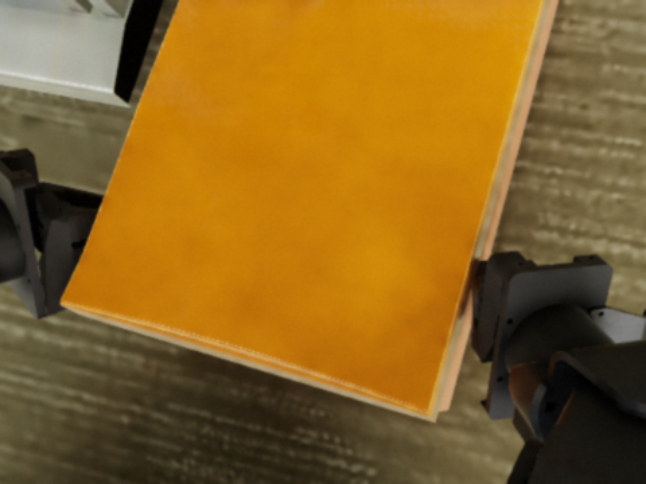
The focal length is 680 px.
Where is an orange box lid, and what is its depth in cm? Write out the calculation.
Location: (364, 121)
Edge pixels: (134, 113), (492, 211)
Size in pixels = sqrt((492 - 134)^2 + (211 - 113)^2) = 371 px
Actual size ≈ 25.3 cm
Distance from the camera = focal length * actual size / size in pixels = 680 * 25.3 / 371 = 46.4 cm
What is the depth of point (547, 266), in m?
0.38
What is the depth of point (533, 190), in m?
0.58
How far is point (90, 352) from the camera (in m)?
0.61
